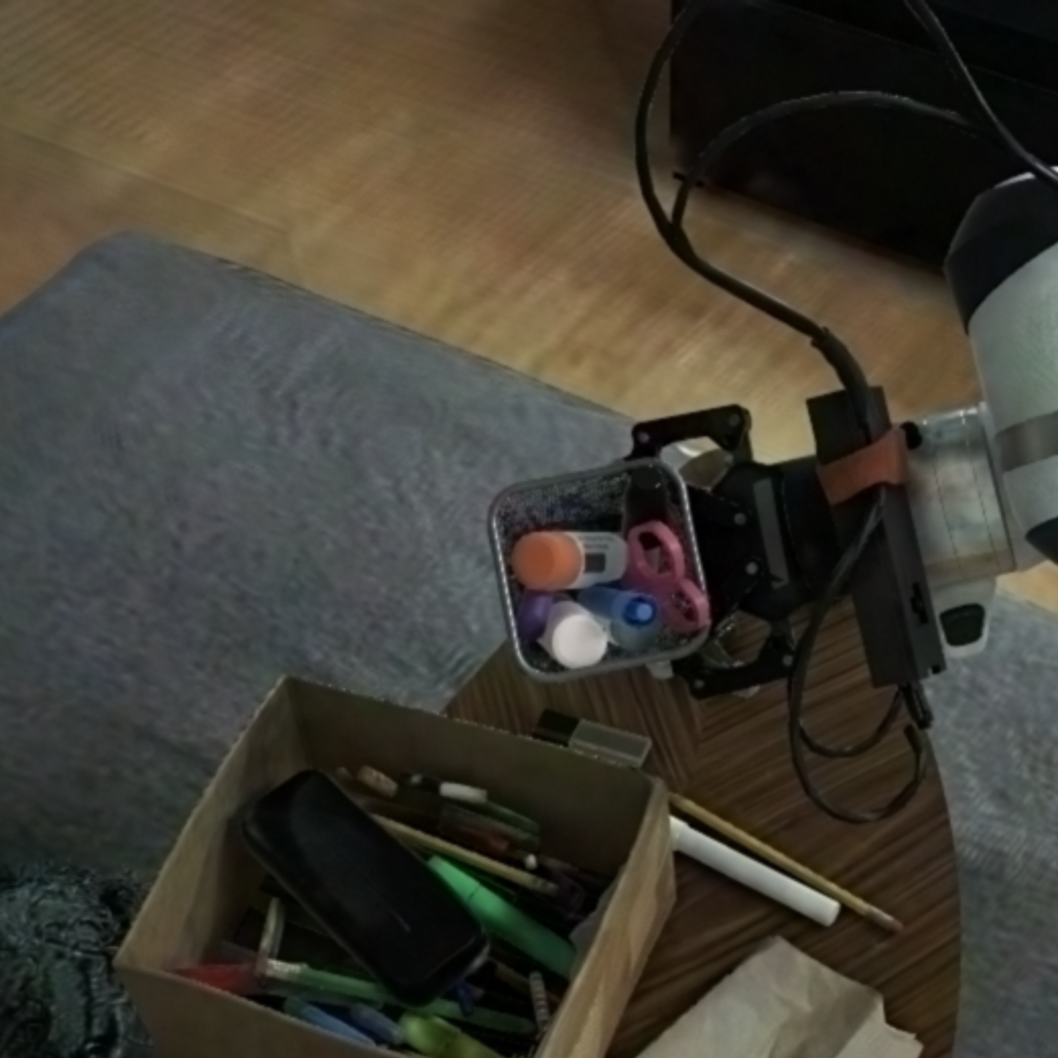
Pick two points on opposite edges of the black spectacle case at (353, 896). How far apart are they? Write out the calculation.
Physical size ≈ 6.1 cm
Edge pixels: (323, 927), (406, 844)
Size in the image = √((406 - 323)² + (927 - 844)²) = 117 px
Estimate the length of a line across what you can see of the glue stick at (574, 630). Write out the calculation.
Physical size ≈ 2.8 cm
Edge pixels: (554, 657), (589, 611)
Size in the image = √((589 - 554)² + (657 - 611)²) = 58 px
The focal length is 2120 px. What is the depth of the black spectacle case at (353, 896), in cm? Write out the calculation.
Depth = focal length × physical size / size in the image = 2120 × 6.1 / 117 = 110.5 cm
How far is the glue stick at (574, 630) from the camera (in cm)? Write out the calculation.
Depth = focal length × physical size / size in the image = 2120 × 2.8 / 58 = 102.3 cm
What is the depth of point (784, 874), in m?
1.199
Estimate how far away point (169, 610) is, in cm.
193.1
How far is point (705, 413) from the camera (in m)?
1.077
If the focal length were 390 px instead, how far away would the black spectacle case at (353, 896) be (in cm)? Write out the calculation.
Depth = focal length × physical size / size in the image = 390 × 6.1 / 117 = 20.3 cm
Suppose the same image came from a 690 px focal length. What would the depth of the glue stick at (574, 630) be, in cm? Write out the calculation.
Depth = focal length × physical size / size in the image = 690 × 2.8 / 58 = 33.3 cm
